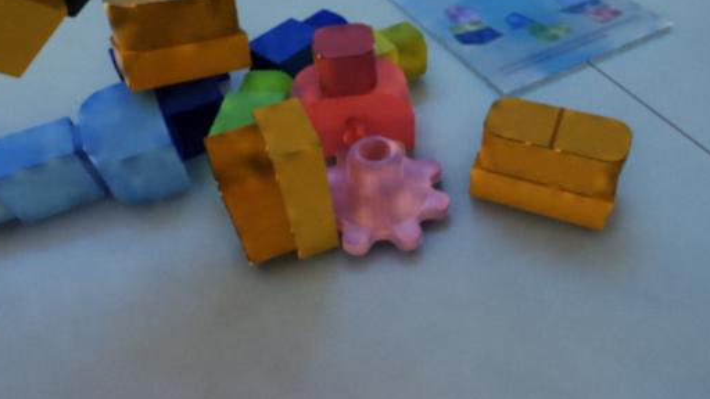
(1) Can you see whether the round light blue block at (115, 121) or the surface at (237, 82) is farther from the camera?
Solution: the surface at (237, 82)
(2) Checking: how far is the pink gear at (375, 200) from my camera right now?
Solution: 22.9 centimeters
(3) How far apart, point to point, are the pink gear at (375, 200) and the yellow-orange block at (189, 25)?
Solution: 12.7 centimeters
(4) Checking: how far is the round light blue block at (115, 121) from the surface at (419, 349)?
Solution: 18.0 centimeters
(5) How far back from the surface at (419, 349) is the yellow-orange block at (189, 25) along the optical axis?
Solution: 6.1 centimeters
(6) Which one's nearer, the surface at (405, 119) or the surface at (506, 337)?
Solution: the surface at (506, 337)
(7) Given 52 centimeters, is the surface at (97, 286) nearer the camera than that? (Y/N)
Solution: Y
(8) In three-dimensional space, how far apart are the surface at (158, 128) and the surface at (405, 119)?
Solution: 11.9 centimeters
